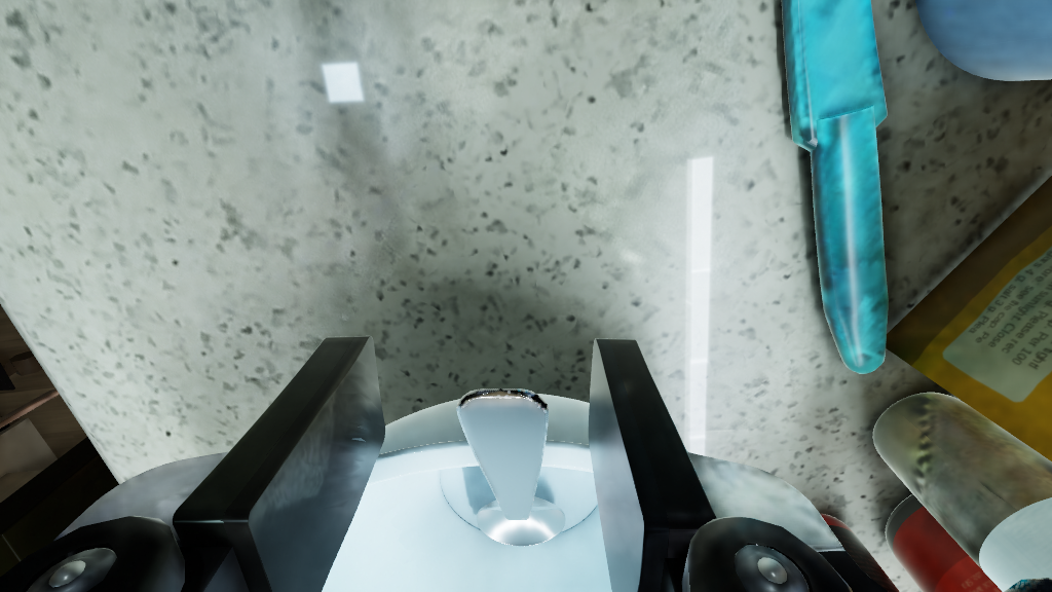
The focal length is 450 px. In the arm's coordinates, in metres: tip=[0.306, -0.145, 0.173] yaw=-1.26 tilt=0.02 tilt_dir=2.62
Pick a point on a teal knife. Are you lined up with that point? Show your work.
Teal knife: pixel (837, 160)
Where the gripper would land: (509, 240)
Error right in the picture ≈ 0.103 m
Error up in the picture ≈ 0.030 m
Picture right, in the arm's axes = (cos(yaw), sin(yaw)) = (cos(-1.26), sin(-1.26)) = (0.306, -0.952)
Picture up, in the arm's axes = (-sin(yaw), cos(yaw)) = (0.952, 0.306)
Move = error right × picture right + error up × picture up = 0.103 × (0.306, -0.952) + 0.030 × (0.952, 0.306) = (0.060, -0.089) m
Goal = tip + move = (0.306, -0.145) + (0.060, -0.089) = (0.366, -0.234) m
Distance to move = √(0.060² + (-0.089)²) = 0.107 m
Lined up (within 0.02 m)? 0.107 ≥ 0.02, so no
